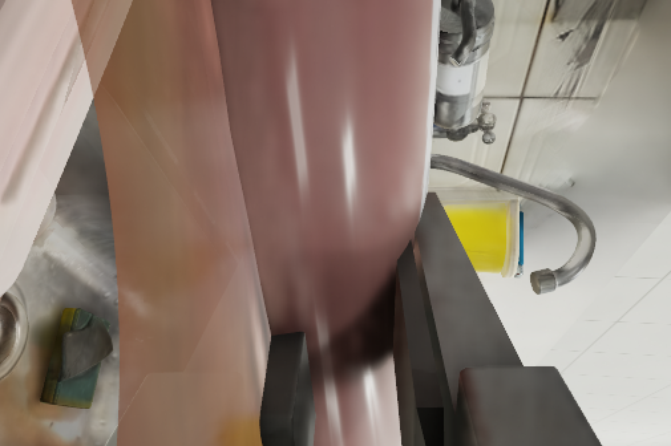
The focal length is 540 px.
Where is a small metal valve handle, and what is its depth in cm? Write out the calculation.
Pixel: (486, 118)
Edges: (487, 100), (487, 144)
Size in pixels = 144 − 100 = 44 px
Physical size ≈ 4.9 cm
Depth = focal length × physical size ÷ size in pixels = 540 × 4.9 ÷ 44 = 60.1 cm
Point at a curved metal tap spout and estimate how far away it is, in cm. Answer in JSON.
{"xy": [574, 266], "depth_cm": 49.6}
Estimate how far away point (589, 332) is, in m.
1.31
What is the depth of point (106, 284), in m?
0.75
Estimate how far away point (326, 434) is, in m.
0.06
